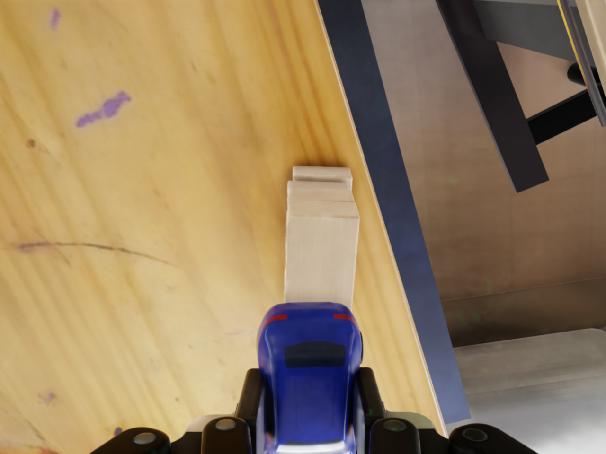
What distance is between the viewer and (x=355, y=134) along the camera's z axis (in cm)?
24.7

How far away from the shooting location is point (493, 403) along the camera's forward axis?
1.05 metres

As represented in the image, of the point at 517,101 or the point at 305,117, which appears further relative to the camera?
the point at 517,101

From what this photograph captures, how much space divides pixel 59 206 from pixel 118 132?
46 mm

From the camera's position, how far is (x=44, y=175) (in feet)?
0.82

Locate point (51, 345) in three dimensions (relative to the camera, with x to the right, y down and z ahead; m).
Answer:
(-0.126, 0.060, 0.286)

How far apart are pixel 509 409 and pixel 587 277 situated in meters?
0.52

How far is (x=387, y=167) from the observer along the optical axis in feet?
2.64

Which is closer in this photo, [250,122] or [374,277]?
[250,122]

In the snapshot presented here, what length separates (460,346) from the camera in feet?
3.92

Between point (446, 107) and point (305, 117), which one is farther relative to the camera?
point (446, 107)

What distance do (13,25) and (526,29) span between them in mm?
715

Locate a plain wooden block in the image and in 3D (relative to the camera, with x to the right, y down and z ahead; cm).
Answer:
(307, 176), at (0.2, -2.1, 23.8)

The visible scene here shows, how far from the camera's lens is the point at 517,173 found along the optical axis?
107.6 centimetres

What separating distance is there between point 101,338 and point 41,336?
0.03 metres

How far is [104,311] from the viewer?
10.97 inches

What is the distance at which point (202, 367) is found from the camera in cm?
29.2

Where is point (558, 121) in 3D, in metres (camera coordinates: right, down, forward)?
(0.467, -0.193, 1.040)
